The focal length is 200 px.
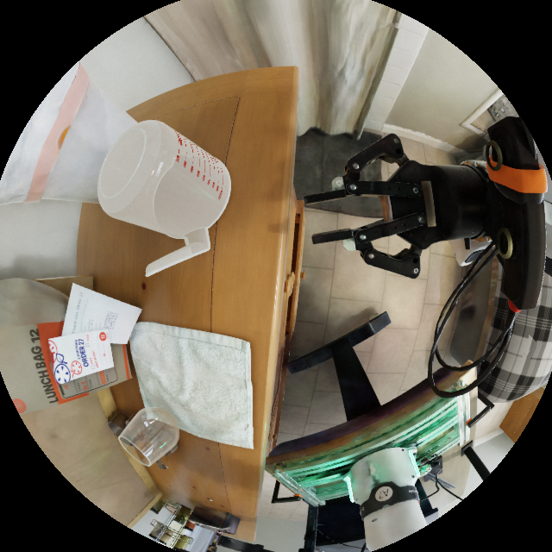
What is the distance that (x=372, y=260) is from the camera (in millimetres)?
163

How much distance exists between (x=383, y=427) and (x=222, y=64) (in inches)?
52.04

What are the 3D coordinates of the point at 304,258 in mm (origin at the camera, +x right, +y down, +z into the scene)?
(157, -96, 1086)

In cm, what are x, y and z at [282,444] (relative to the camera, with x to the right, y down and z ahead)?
(1.8, 47.8, 43.0)

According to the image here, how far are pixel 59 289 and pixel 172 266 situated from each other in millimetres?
259

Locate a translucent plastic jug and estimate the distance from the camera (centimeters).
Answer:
(171, 204), 16.4 centimeters

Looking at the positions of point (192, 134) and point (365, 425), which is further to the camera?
point (365, 425)

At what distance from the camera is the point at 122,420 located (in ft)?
0.948

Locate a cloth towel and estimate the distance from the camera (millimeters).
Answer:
(206, 405), 261 millimeters

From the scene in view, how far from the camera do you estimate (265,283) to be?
235 millimetres

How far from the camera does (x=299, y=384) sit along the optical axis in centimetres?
114.0

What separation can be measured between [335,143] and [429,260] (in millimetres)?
901

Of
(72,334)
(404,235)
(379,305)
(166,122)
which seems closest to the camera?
(404,235)

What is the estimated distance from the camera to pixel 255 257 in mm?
235

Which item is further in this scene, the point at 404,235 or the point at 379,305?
the point at 379,305

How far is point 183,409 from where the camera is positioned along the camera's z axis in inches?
10.76

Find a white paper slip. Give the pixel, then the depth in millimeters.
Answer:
(116,320), 244 millimeters

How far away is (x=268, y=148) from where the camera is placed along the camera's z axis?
223 millimetres

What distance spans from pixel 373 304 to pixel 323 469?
2.969ft

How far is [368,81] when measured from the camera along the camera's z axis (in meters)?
0.506
